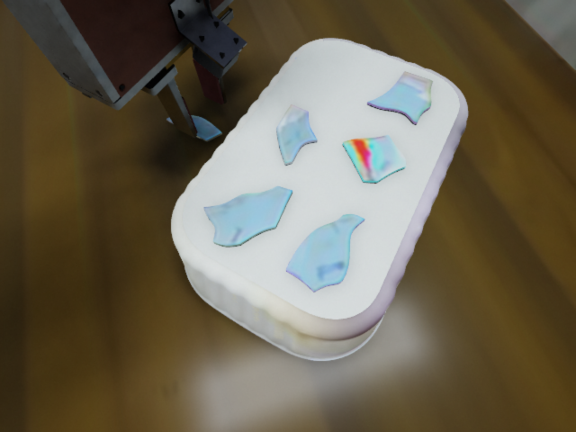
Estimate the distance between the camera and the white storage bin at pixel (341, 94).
25.3cm
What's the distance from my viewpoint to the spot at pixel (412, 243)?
20.5cm
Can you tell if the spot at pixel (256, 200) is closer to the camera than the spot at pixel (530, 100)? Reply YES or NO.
YES
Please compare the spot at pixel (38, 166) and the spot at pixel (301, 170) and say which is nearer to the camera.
the spot at pixel (301, 170)
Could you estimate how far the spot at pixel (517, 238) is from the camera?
27.3cm
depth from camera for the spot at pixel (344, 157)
22.9cm
